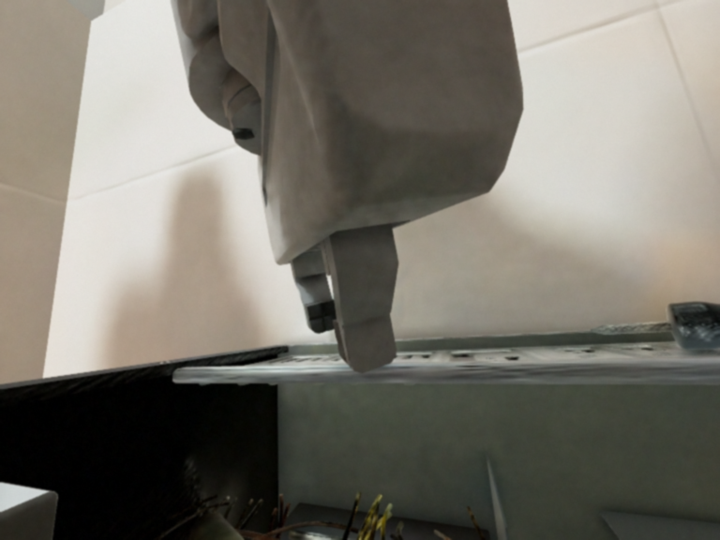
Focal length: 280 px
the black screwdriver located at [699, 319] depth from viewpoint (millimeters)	134
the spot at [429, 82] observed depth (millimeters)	41
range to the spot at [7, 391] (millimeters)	93
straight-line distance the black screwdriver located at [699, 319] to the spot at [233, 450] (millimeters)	289
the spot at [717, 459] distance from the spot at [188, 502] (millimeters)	318
